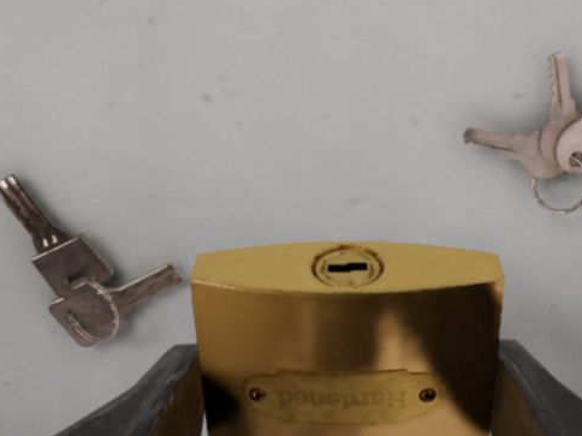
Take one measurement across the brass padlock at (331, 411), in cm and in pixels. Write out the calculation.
Physical size: about 5.6 cm
Edges: (204, 411), (491, 411)
Size in the image = 491 - 204 = 287 px
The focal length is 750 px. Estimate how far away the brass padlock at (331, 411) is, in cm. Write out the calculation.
Depth = focal length * physical size / size in the image = 750 * 5.6 / 287 = 14.6 cm
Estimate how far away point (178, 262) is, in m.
0.223
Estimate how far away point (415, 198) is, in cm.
21.3
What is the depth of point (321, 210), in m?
0.215
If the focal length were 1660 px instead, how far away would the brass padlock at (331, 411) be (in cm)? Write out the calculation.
Depth = focal length * physical size / size in the image = 1660 * 5.6 / 287 = 32.4 cm
